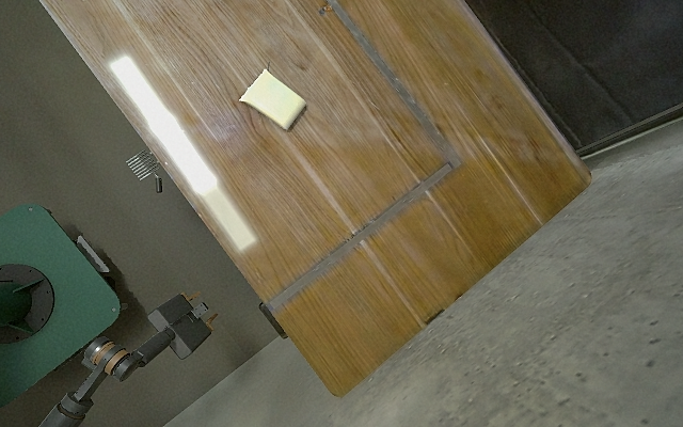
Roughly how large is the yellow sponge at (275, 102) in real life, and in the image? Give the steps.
Real size ≈ 10.7 cm
Edges: (251, 84), (296, 118)
Apparent size = √((296 - 251)² + (118 - 84)²) = 56 px
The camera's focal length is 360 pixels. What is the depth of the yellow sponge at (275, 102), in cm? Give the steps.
Distance = focal length × real size / apparent size = 360 × 10.7 / 56 = 68.8 cm
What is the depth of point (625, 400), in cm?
32.6
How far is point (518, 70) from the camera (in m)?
0.84
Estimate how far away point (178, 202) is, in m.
1.49
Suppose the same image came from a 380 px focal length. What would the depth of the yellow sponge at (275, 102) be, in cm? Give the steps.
Distance = focal length × real size / apparent size = 380 × 10.7 / 56 = 72.6 cm
